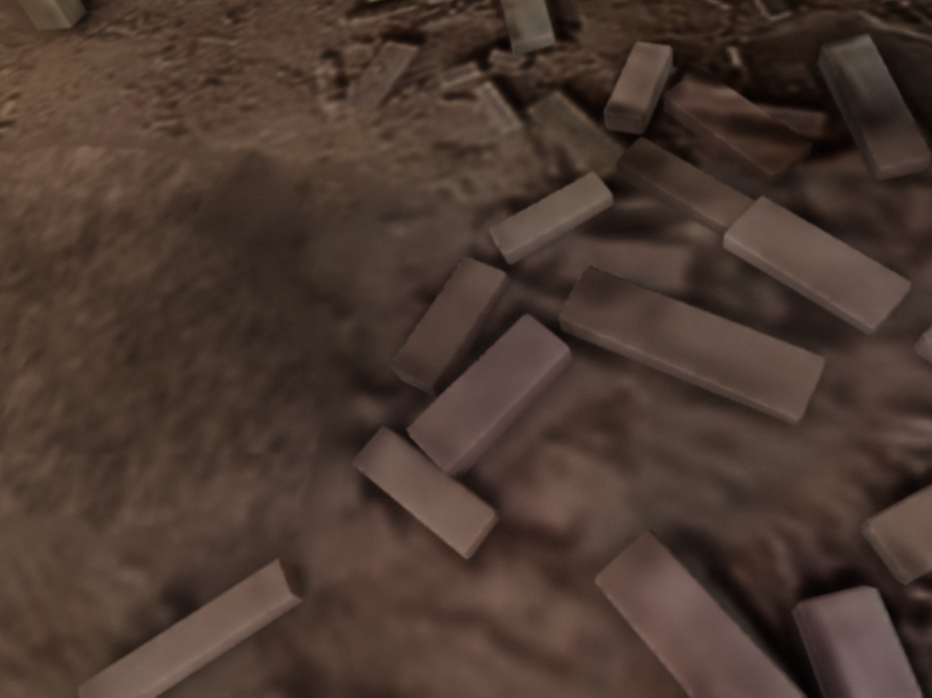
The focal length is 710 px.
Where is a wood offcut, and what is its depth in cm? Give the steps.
Pixel: (832, 631)
Edge pixels: (813, 667), (898, 635)
Apparent span = √((898 − 813)² + (667 − 635)²) = 91 px
Physical span ≈ 3.2 cm
Depth = focal length × physical span ÷ apparent span = 710 × 3.2 ÷ 91 = 25.0 cm
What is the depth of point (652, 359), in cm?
32.9
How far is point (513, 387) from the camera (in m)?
0.333
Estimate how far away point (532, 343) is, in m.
0.342
